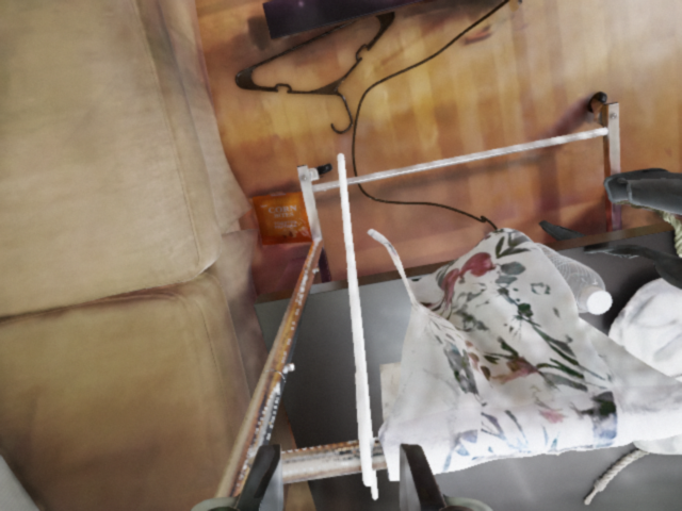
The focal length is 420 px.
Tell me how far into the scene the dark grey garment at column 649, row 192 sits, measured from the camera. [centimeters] 53.2 cm
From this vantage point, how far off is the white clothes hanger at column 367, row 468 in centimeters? 27.5 cm
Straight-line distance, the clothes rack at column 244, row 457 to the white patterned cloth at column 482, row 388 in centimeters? 18.1 cm
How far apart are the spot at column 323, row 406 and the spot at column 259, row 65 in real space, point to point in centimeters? 80.1 cm
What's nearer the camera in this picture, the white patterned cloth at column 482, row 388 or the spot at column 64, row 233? the white patterned cloth at column 482, row 388
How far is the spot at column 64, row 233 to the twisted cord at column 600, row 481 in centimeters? 102.9 cm
